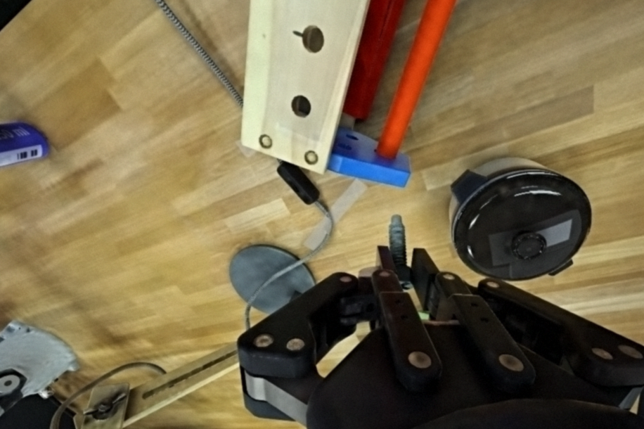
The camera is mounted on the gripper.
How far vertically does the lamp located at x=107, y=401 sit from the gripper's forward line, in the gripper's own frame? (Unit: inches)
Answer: 5.9 inches down
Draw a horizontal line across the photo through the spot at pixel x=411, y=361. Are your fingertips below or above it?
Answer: Above
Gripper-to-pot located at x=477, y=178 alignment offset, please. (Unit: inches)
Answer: 3.6 inches to the right; 1.4 inches up
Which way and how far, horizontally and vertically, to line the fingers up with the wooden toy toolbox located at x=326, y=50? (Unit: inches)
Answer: 1.8 inches to the left; 5.0 inches up
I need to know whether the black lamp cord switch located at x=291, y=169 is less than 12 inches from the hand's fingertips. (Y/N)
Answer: Y
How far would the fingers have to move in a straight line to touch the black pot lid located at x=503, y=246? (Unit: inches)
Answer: 6.1 inches
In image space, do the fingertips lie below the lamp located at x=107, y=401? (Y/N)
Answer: N
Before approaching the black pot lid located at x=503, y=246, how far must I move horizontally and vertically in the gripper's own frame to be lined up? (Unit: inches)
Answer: 4.8 inches to the right; 1.1 inches down
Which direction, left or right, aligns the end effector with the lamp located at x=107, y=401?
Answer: Left
